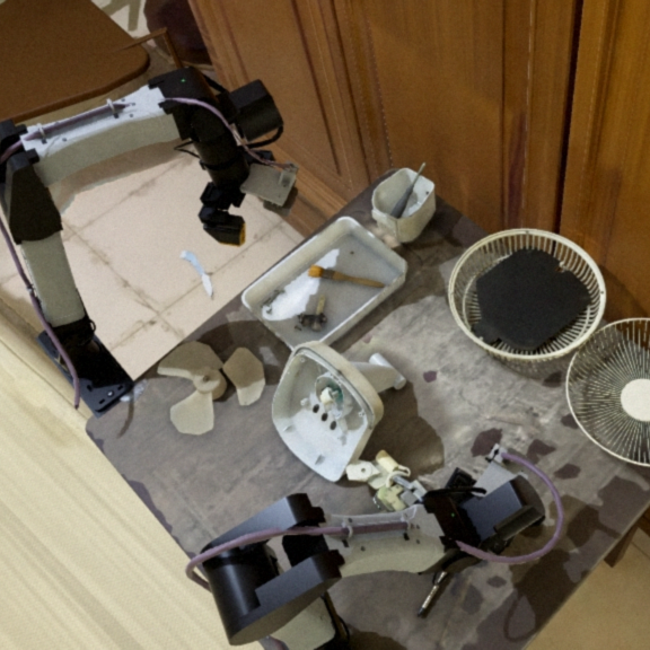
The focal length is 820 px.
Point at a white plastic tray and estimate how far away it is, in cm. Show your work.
Pixel: (339, 305)
Opposite edges: (271, 330), (382, 241)
Size in pixels = √((382 − 271)² + (330 − 241)²) = 142 px
Physical size ≈ 24.2 cm
Distance from the camera = focal length × physical size ÷ size in pixels = 820 × 24.2 ÷ 142 = 139.7 cm
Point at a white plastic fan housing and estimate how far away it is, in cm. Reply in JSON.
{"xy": [305, 435], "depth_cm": 126.5}
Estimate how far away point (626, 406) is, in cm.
126.0
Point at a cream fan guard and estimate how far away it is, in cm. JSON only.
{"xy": [509, 358], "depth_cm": 129.6}
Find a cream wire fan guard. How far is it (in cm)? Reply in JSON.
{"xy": [648, 405], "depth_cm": 125.8}
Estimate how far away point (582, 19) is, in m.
1.040
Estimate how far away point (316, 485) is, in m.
1.236
